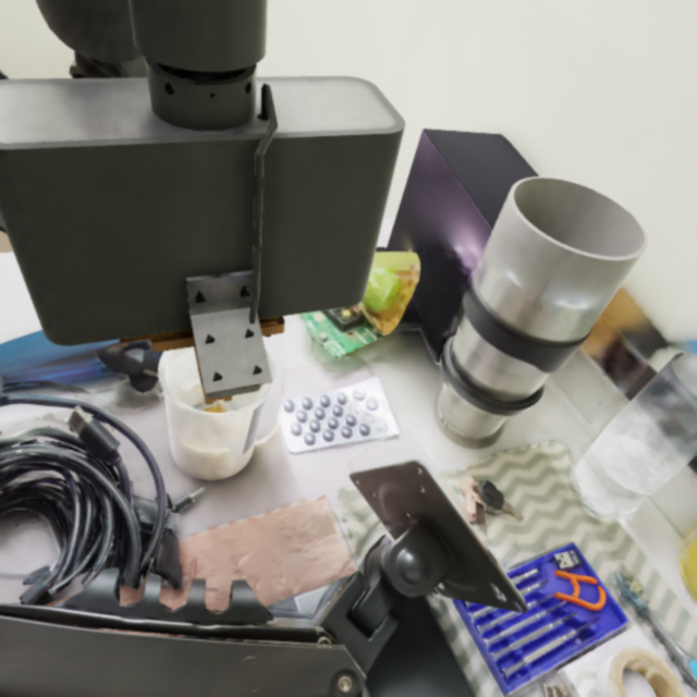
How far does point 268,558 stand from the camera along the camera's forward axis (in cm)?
43.6

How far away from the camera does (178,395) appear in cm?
46.3

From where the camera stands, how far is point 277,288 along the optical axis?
253 millimetres

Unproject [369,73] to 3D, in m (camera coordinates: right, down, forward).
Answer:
(0.031, -0.398, 0.862)

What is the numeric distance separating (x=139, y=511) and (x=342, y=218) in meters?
0.286

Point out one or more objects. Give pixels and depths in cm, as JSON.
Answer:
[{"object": "blue precision screwdriver case", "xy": [600, 626], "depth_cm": 44.6}, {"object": "tumbler", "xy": [590, 240], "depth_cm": 46.6}]

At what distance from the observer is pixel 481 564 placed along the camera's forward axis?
0.357 metres

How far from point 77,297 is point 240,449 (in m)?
0.245

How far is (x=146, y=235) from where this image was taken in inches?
8.37

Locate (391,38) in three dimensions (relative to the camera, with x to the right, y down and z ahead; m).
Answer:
(0.058, -0.415, 0.798)

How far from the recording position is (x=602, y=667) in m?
0.409

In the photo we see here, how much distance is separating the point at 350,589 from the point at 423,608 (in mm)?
77

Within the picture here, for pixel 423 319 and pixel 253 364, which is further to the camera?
pixel 423 319

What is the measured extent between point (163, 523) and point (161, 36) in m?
0.320

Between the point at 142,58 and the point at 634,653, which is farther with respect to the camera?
the point at 634,653

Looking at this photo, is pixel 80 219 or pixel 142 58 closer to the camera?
pixel 80 219

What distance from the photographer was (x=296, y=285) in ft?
0.838

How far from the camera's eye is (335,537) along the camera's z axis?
0.458m
